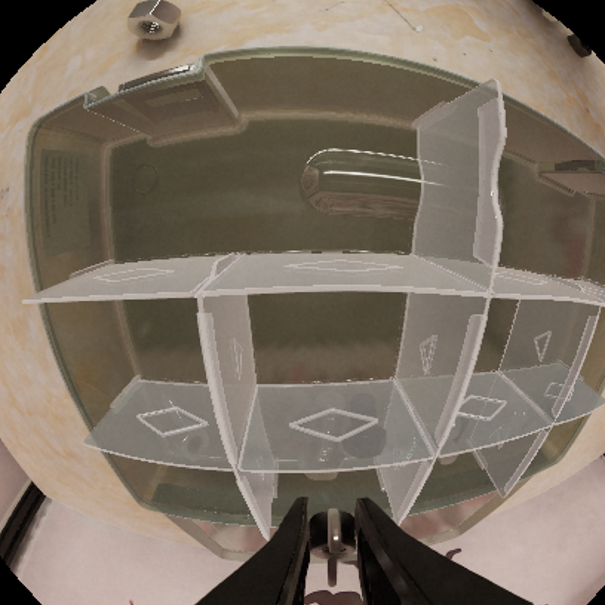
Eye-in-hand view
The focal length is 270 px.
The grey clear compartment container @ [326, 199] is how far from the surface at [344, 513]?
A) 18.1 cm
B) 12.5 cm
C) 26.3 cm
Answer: B
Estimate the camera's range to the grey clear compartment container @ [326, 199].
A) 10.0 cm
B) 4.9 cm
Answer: A
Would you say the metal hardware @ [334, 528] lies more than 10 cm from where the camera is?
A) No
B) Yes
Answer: A
